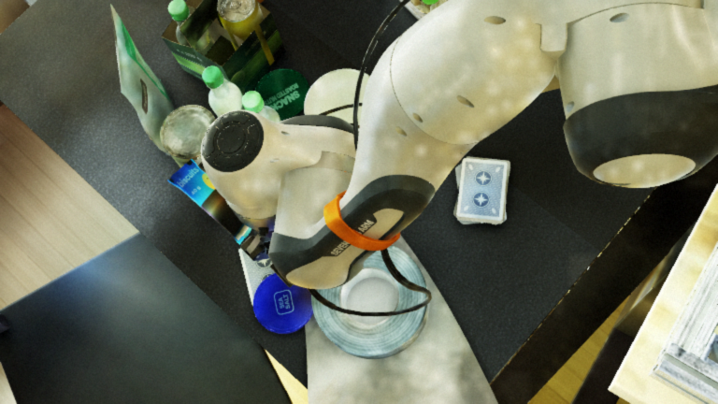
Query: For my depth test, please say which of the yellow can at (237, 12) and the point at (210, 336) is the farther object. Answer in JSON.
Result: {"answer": "point at (210, 336)"}
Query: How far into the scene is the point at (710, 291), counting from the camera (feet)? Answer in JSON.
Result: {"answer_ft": 3.4}
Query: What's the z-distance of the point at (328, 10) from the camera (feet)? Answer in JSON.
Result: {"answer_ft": 4.3}
